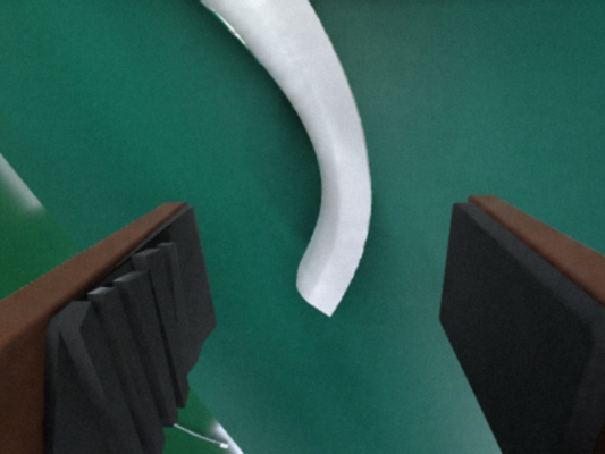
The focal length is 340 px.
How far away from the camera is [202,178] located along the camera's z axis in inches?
5.64

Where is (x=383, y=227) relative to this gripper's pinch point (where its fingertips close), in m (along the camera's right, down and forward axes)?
(0.030, -0.007, 0.078)

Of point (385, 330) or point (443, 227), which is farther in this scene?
point (385, 330)

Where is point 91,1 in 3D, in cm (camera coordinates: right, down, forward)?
(-7.4, -7.9, 12.2)

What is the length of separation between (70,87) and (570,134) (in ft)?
0.620

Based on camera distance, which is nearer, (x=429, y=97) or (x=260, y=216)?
(x=429, y=97)

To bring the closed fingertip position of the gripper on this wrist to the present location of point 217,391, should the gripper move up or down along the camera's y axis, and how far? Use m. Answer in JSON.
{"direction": "down", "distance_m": 0.082}

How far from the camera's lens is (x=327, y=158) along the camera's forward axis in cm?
9.7

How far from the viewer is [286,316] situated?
0.545ft

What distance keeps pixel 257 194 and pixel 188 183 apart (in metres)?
0.029

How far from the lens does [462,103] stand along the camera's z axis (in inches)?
4.92

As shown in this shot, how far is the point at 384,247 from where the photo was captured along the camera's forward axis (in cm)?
14.9

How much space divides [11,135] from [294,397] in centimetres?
17.8

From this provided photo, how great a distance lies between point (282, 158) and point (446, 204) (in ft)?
0.228

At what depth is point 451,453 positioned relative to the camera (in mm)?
193

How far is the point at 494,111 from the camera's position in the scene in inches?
4.92

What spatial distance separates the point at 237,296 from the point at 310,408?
7.8 cm

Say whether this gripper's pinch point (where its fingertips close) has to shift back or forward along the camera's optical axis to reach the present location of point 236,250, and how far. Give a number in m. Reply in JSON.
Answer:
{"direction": "forward", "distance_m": 0.087}

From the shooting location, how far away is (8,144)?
0.144m

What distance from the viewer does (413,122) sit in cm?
12.9

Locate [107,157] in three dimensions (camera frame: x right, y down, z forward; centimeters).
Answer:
(-8.0, -2.9, 14.3)

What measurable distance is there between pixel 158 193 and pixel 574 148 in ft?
0.542

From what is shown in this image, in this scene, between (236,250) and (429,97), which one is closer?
(429,97)

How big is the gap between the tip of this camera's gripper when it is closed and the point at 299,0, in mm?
57

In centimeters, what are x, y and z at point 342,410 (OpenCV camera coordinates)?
(2.2, 10.0, 18.7)
